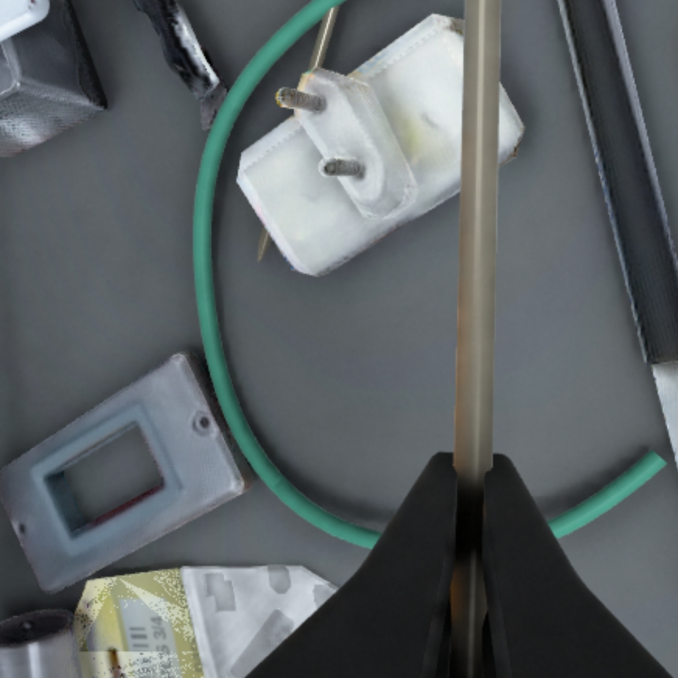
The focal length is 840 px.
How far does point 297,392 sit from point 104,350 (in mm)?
71

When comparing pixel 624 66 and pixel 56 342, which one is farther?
pixel 56 342

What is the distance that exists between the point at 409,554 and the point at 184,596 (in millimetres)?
218

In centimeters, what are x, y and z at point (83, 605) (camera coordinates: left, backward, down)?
(8.4, -29.7, 8.9)

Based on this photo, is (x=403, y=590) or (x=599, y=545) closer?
(x=403, y=590)

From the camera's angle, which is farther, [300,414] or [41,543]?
[41,543]

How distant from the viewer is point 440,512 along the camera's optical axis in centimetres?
9.0

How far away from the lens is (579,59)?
0.701 feet

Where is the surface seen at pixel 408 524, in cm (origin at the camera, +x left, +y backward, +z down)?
(-0.7, -8.7, 1.9)

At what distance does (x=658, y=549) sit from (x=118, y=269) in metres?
0.187

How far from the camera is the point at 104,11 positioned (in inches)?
10.85

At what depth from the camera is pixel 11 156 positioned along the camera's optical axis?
0.291 meters

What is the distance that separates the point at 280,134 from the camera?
23.3cm

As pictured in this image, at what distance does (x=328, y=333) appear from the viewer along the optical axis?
0.842 feet

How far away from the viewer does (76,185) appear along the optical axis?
28.7cm

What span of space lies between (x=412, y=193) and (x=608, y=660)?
0.551ft

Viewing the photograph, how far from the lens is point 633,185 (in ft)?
0.695
